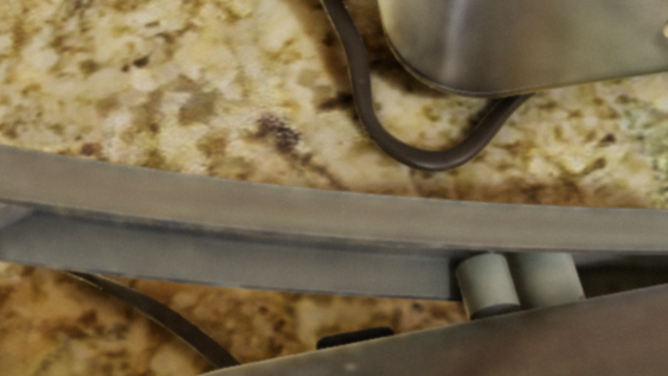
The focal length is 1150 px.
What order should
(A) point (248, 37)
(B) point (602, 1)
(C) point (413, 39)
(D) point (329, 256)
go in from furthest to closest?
(A) point (248, 37), (C) point (413, 39), (B) point (602, 1), (D) point (329, 256)

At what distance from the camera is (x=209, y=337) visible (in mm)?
386

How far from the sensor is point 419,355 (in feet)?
0.81

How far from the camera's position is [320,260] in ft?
0.83

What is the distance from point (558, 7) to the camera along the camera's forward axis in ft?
1.26

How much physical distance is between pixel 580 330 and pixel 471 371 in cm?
2.6

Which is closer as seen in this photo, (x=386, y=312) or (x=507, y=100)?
(x=386, y=312)

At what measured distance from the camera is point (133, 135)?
43.2 cm

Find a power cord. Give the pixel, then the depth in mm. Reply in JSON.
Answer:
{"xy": [213, 355], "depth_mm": 382}

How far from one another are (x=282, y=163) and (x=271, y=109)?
0.95 inches

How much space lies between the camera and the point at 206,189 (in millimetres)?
223

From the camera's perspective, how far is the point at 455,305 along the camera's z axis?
0.40 m

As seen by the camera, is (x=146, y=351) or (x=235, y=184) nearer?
(x=235, y=184)

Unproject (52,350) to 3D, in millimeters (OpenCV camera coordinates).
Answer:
(-95, 55, 387)

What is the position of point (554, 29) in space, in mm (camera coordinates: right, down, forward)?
(74, -53, 393)

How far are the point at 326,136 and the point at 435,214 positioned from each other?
0.19 metres

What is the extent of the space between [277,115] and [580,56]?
0.11m

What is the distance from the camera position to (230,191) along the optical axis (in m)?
0.23
